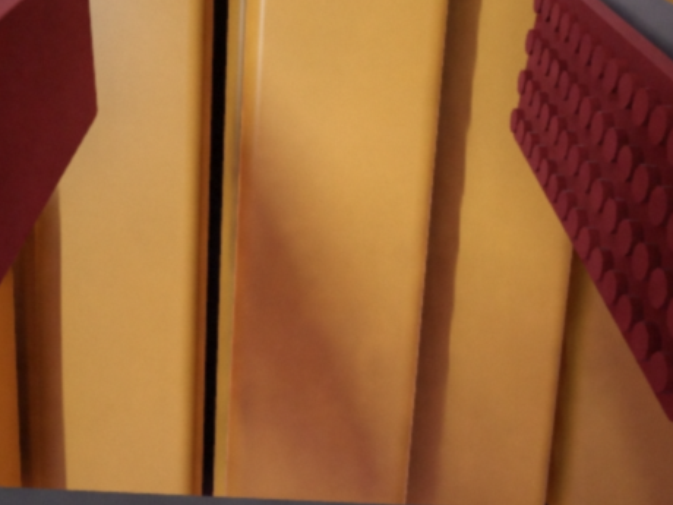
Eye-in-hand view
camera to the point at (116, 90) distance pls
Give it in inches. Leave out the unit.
5.9

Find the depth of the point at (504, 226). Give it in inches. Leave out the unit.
6.3

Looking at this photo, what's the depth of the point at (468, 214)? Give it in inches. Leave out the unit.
6.2

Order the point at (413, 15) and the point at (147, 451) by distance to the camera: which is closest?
point at (413, 15)

